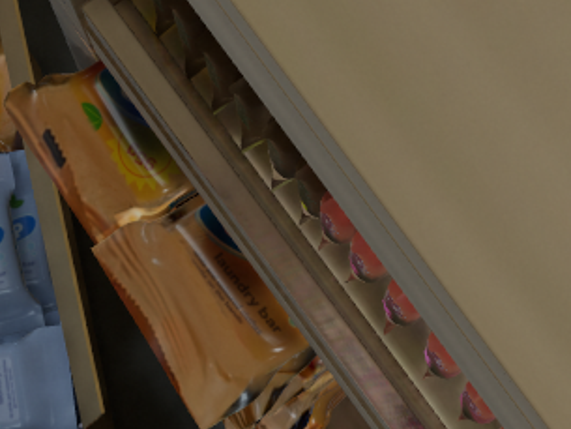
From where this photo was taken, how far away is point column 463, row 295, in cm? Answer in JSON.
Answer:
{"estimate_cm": 40.7}
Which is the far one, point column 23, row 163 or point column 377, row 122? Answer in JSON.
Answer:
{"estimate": "point column 23, row 163"}
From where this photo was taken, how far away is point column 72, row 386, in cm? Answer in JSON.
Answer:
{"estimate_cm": 154.0}
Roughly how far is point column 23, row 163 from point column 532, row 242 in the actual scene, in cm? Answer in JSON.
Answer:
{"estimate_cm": 122.8}
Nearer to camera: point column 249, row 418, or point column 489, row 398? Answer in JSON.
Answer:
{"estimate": "point column 489, row 398"}
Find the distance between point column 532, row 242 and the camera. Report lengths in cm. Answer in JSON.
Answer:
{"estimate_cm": 40.8}
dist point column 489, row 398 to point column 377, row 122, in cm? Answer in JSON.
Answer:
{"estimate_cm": 7.4}
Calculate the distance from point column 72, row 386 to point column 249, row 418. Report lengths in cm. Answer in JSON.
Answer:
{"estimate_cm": 63.1}
